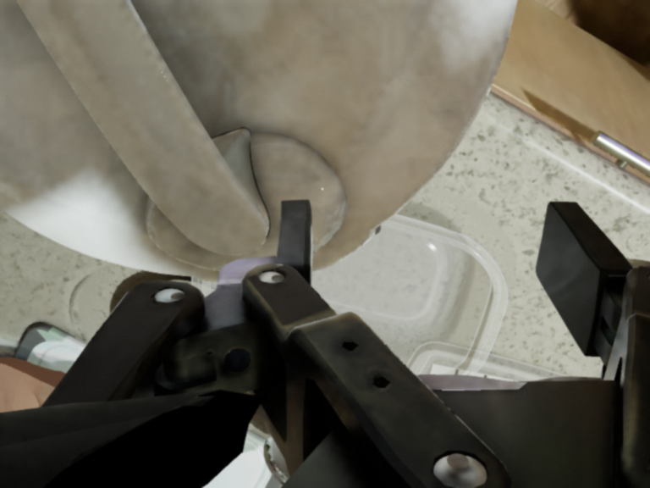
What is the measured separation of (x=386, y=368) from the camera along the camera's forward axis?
93mm

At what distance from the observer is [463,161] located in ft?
1.61

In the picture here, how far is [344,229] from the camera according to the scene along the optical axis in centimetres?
26.0

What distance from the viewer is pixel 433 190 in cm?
50.7

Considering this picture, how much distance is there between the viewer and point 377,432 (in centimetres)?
8.2

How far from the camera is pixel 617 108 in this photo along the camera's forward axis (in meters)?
0.78

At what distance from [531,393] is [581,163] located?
1.353 feet

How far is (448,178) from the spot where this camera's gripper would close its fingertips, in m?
0.33

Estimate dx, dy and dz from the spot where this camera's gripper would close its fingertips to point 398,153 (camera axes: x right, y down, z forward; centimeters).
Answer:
(0.0, -2.8, 5.9)

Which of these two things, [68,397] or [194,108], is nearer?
[68,397]

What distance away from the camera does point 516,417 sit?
96 millimetres

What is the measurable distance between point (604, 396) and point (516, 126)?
1.304 feet

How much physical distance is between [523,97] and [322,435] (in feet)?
1.91

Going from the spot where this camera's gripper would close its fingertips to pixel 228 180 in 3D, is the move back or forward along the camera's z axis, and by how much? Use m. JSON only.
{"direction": "forward", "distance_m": 0.049}

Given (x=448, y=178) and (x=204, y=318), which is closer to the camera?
(x=204, y=318)

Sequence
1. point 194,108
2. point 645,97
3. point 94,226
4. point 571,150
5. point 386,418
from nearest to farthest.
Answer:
point 386,418
point 194,108
point 94,226
point 571,150
point 645,97

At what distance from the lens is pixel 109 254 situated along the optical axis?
290mm

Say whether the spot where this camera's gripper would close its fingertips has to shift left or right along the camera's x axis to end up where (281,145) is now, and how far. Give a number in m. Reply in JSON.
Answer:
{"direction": "left", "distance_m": 0.041}

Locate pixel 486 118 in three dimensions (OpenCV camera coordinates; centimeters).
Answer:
(11.4, -8.9, 47.1)

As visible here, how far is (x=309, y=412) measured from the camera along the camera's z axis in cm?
10.4

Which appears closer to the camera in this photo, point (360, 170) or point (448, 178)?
point (360, 170)

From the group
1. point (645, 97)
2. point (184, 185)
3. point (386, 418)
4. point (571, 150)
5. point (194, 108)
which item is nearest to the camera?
point (386, 418)

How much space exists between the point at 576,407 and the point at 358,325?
3.4 cm

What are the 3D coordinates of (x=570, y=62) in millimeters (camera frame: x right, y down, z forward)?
(317, -234, 860)

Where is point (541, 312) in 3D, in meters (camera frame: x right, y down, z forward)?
(0.176, 0.055, 0.542)

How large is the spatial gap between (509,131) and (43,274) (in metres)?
0.45

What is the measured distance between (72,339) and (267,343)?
1.977 ft
